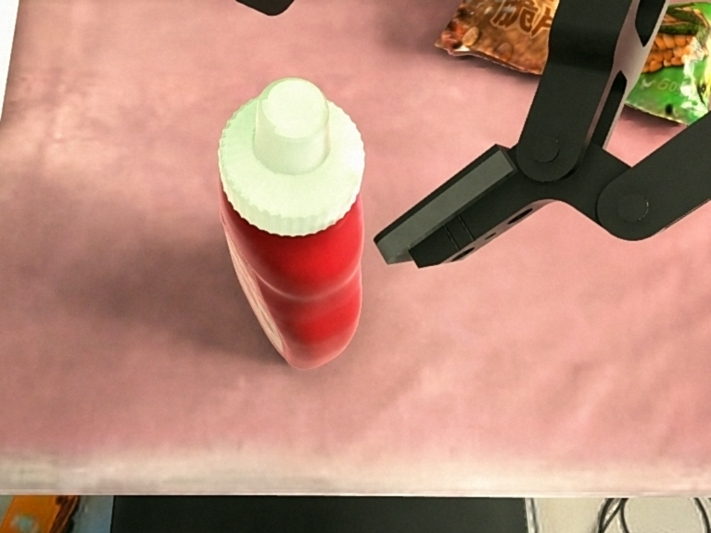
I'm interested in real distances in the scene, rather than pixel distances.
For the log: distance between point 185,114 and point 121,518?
638 mm

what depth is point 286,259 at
160 mm

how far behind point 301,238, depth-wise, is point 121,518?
587 mm

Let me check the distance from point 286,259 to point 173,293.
147 mm

